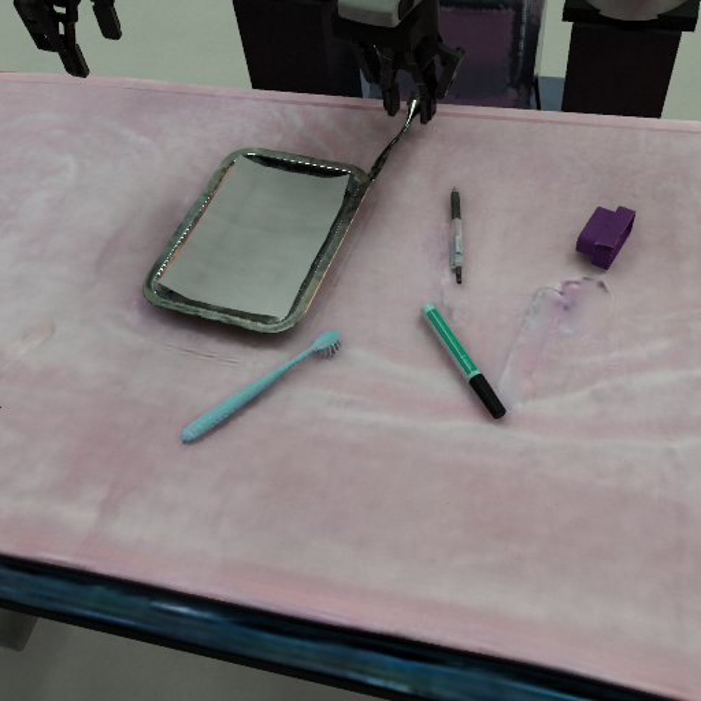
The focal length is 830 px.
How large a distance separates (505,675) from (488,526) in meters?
0.121

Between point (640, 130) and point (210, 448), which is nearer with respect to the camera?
point (210, 448)

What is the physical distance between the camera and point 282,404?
797 millimetres

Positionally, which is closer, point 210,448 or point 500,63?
point 210,448

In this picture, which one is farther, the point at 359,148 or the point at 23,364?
the point at 359,148

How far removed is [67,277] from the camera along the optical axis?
3.034ft

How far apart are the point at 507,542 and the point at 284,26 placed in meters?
0.886

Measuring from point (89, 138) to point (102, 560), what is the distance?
590 millimetres

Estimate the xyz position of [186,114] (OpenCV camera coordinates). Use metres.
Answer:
(-0.213, -0.308, 1.076)

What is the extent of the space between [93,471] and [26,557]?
0.095 meters

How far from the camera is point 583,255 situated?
2.855ft

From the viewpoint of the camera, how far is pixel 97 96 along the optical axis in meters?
1.118

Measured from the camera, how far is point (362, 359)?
81.9 centimetres

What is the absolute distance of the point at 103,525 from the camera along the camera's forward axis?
0.736 meters

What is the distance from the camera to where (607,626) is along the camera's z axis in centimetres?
64.2

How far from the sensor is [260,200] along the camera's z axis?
3.144ft

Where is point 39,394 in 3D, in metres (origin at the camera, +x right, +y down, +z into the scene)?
(-0.314, 0.045, 0.832)
